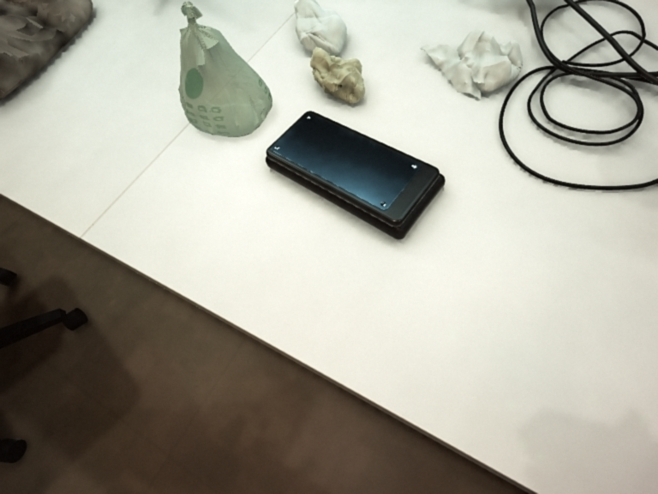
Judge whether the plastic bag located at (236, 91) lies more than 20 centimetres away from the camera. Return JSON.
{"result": true}
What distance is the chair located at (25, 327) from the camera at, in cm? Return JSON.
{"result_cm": 108.0}
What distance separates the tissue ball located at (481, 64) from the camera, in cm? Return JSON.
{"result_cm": 42.4}
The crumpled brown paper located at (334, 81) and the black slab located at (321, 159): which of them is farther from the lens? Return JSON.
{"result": "crumpled brown paper"}
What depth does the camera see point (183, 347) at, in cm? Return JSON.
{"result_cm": 110.5}
